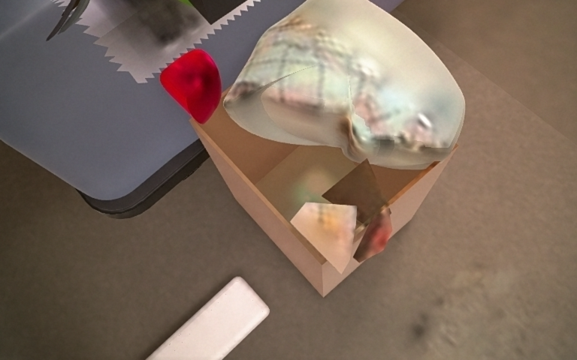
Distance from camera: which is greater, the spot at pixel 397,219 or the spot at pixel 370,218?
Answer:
spot at pixel 397,219
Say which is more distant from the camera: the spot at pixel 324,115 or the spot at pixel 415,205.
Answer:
spot at pixel 415,205
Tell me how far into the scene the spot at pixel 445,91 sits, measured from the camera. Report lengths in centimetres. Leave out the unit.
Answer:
43.0
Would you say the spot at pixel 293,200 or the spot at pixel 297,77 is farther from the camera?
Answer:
spot at pixel 293,200
